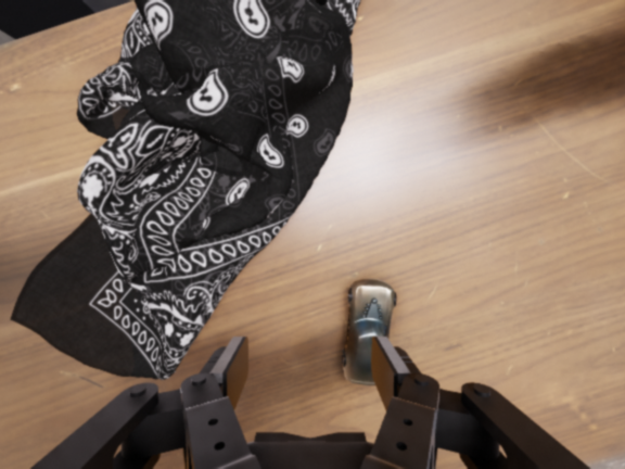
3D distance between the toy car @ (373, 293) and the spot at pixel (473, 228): 9.5 centimetres
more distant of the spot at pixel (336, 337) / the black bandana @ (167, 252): the spot at pixel (336, 337)
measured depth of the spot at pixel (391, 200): 22.6 centimetres
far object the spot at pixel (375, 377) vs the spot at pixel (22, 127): the spot at pixel (22, 127)
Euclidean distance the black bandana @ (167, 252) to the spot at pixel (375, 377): 13.7 centimetres
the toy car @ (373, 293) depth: 21.5 centimetres
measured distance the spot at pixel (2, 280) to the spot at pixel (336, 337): 27.8 centimetres
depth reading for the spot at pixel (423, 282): 22.9 centimetres
